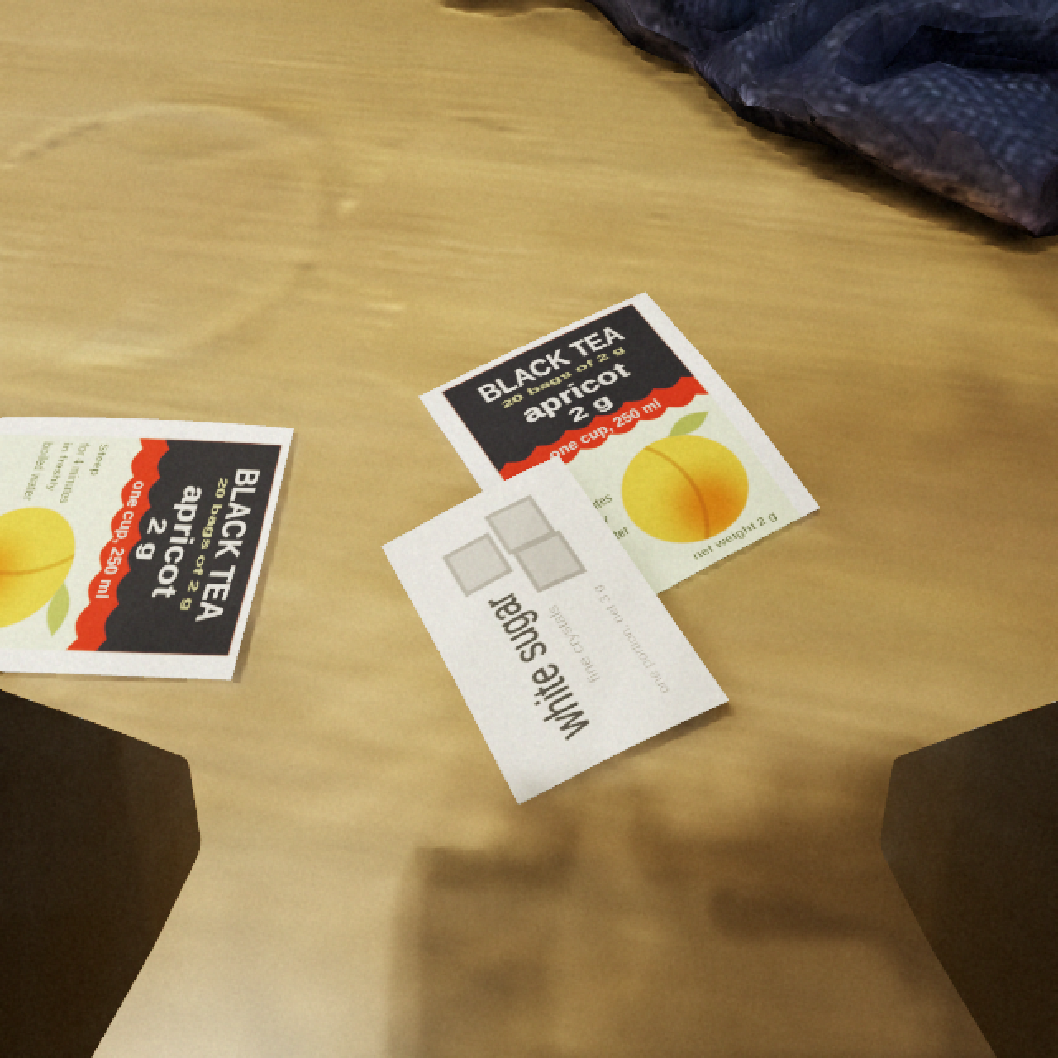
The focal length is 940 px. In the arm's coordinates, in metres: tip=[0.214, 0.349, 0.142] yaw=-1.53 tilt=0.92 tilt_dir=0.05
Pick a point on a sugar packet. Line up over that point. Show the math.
Sugar packet: at (579, 678)
Spot straight below the gripper: (543, 898)
Error right in the picture ≈ 0.006 m
Error up in the picture ≈ 0.035 m
Picture right, in the arm's axes = (cos(yaw), sin(yaw)) = (cos(-1.53), sin(-1.53)) = (0.041, -0.999)
Picture up, in the arm's axes = (-sin(yaw), cos(yaw)) = (0.999, 0.041)
Move = error right × picture right + error up × picture up = 0.006 × (0.041, -0.999) + 0.035 × (0.999, 0.041) = (0.035, -0.005) m
Goal = tip + move = (0.214, 0.349) + (0.035, -0.005) = (0.249, 0.344) m
Length of the move = √(0.035² + (-0.005)²) = 0.035 m
Lined up already (within 0.02 m)? 0.035 ≥ 0.02, so no
